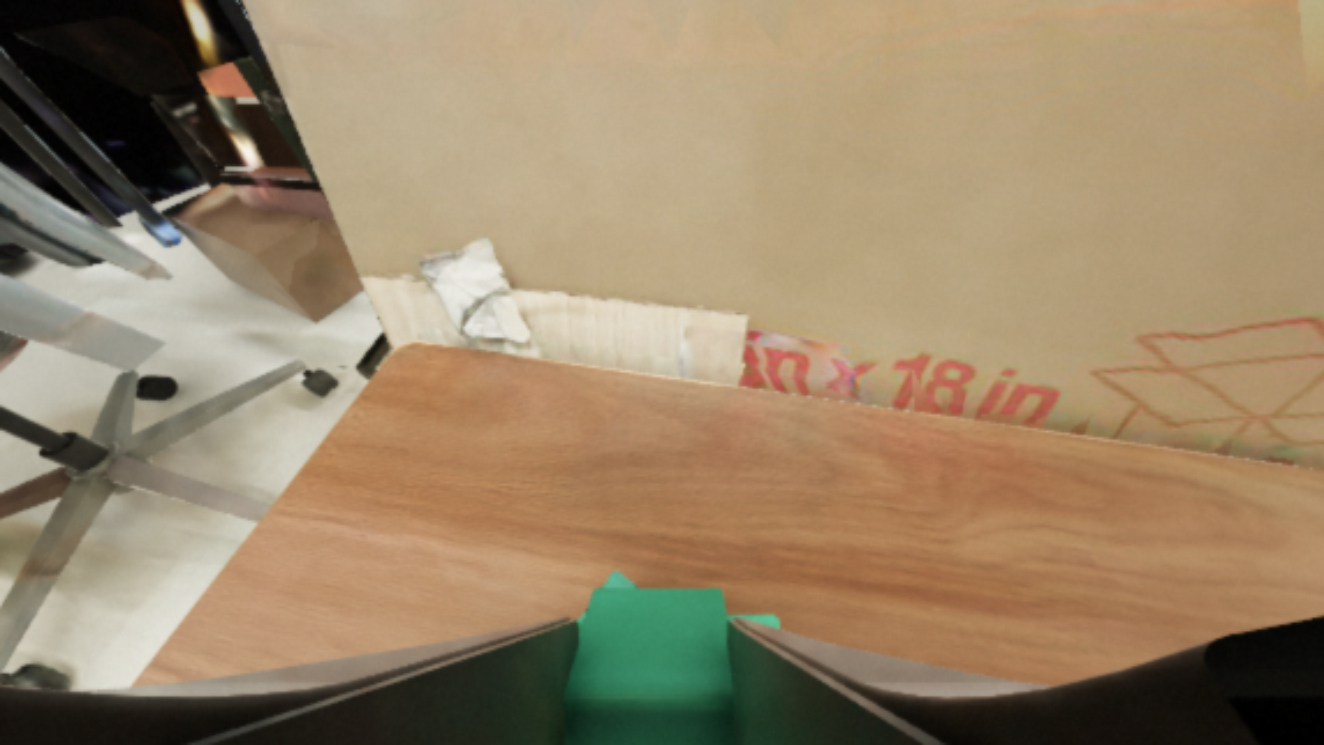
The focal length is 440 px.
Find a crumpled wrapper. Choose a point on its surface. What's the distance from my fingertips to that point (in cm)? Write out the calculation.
Where the fingertips would meet: at (647, 640), depth ≈ 8.3 cm
Crumpled wrapper: at (477, 264), depth ≈ 23.3 cm
Ahead = object depth - fingertip depth = 23.3 - 8.3 = 15.0 cm
Right of the fingertips ≈ -10.0 cm
Down from the fingertips ≈ -9.6 cm
Straight-line distance = √(ahead² + right² + down²) = √(15.0² + (-10.0)² + (-9.6)²) = 20.4 cm
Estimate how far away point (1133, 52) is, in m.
0.143
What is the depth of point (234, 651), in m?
0.155
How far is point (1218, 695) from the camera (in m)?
0.010
